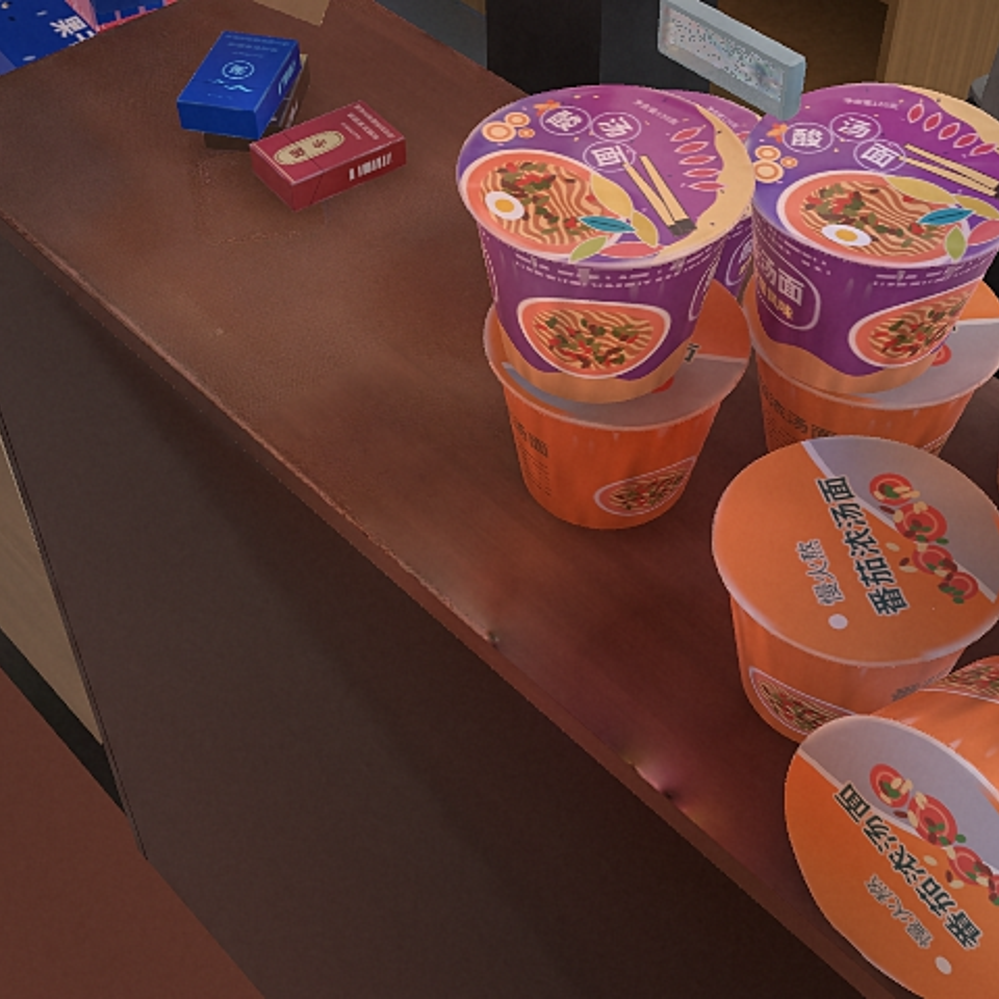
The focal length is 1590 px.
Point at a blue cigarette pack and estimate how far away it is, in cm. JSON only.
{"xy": [217, 103], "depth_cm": 105.2}
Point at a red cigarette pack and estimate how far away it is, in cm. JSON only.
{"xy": [373, 146], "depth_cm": 105.8}
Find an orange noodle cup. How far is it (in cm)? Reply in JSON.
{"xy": [916, 854], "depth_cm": 64.3}
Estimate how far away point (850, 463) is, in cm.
75.4
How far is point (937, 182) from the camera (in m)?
0.72
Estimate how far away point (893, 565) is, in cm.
71.1
